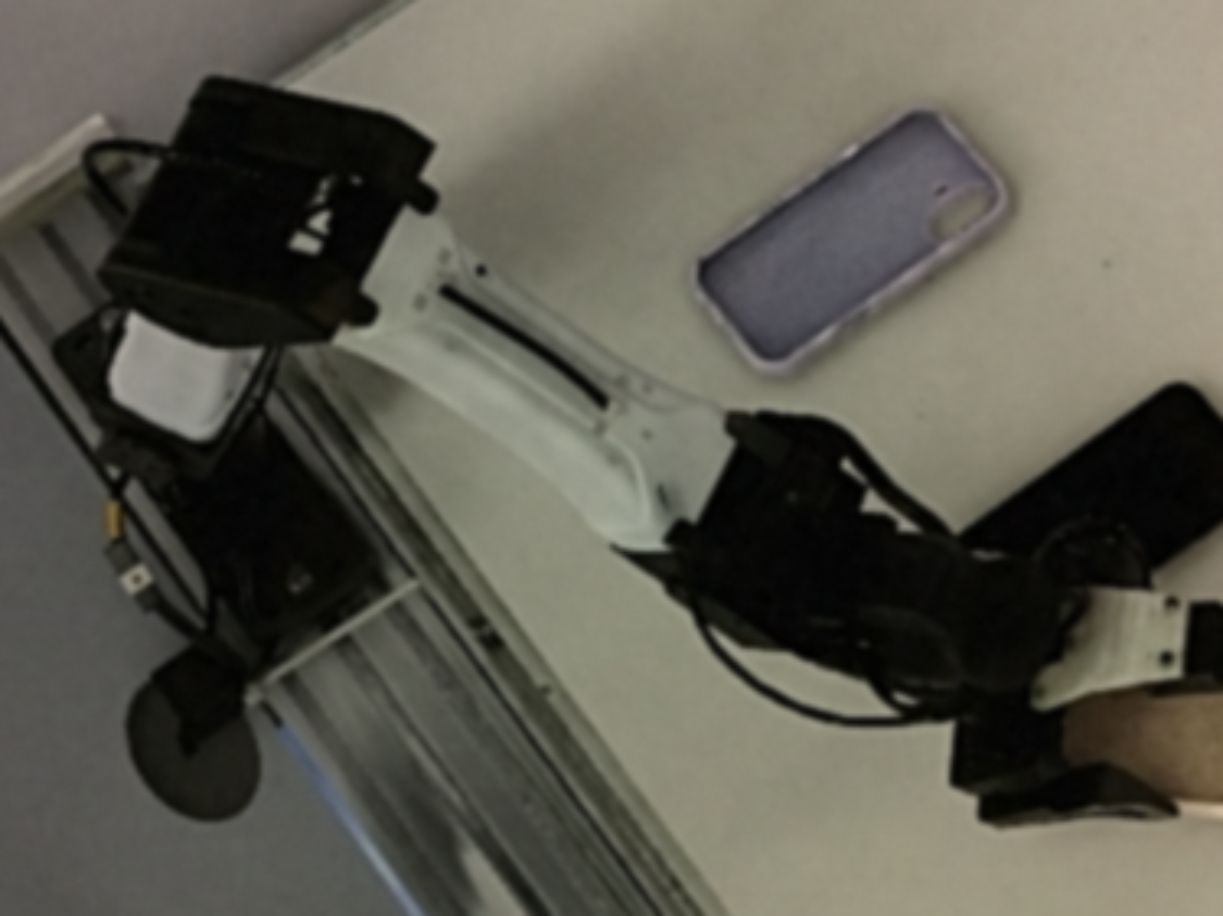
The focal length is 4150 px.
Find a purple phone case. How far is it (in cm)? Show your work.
Pixel: (852, 246)
Opposite edges: (724, 329), (974, 149)
Size in pixels = √((974 − 724)² + (329 − 149)²) = 308 px
Physical size ≈ 15.3 cm
Depth = focal length × physical size ÷ size in pixels = 4150 × 15.3 ÷ 308 = 206.2 cm
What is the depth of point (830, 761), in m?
1.942
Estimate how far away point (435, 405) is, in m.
2.047
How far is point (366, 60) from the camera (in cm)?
213.0
